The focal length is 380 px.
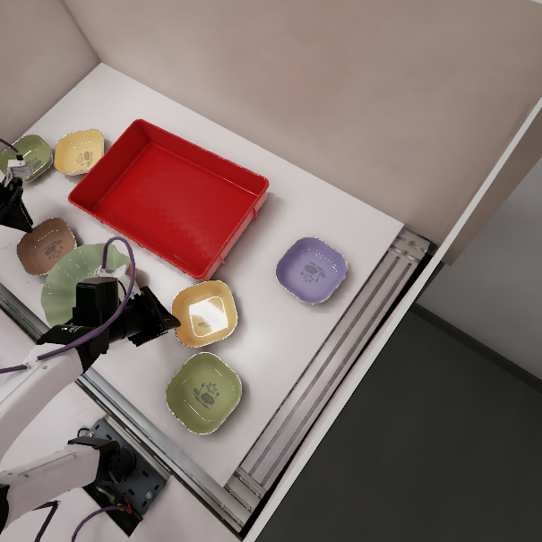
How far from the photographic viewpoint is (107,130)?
113.6cm

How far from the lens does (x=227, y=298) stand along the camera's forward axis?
0.89 meters

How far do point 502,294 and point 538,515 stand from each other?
831 mm

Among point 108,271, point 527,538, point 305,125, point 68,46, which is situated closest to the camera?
point 108,271

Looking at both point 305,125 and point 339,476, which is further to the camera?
point 339,476

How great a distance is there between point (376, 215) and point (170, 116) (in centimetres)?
66.9

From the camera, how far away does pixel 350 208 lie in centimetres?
94.0

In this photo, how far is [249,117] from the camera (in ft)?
3.12

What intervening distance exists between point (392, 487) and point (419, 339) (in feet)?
1.81

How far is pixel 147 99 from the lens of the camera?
1160 mm

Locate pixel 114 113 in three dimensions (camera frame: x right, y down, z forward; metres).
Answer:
(-0.473, -0.477, 1.158)

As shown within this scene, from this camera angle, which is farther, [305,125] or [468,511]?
[468,511]

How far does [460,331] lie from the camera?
1453mm

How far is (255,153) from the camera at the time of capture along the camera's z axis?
1.04m

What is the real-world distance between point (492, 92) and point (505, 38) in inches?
2.92

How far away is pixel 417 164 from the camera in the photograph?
2.316ft

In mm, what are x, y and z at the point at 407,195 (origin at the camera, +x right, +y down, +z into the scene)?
(288, -159, 805)

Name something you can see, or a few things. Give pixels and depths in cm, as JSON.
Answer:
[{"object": "yellow dish", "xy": [75, 144], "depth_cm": 112.3}, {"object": "purple dish", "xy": [322, 273], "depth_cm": 88.7}, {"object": "green dish", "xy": [202, 384], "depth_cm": 83.2}, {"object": "red plastic bin", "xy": [150, 193], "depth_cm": 102.8}]
